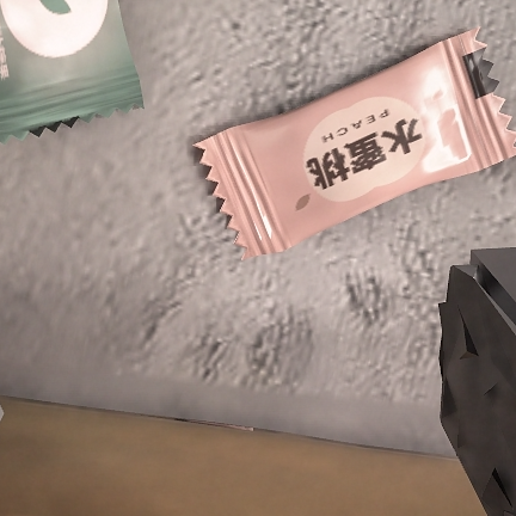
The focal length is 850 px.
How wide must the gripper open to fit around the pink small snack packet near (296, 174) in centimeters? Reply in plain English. 2.1 centimetres wide.
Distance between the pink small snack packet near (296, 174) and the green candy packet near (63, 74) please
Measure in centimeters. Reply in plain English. Around 4.2 centimetres, point to point.
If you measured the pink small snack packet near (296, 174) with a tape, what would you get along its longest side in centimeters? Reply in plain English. 4.8 centimetres.
